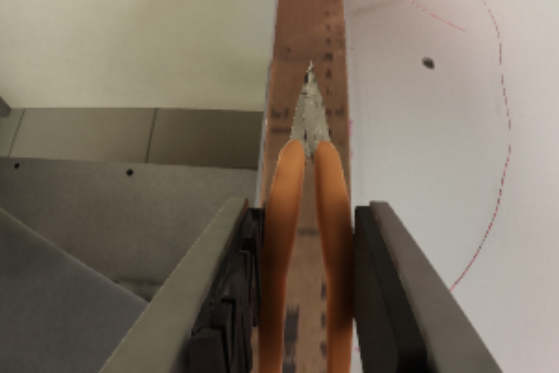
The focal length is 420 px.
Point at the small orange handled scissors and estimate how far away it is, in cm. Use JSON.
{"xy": [324, 153], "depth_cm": 9.2}
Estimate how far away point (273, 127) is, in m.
0.165
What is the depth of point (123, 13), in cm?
78.6
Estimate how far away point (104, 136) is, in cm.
106.3
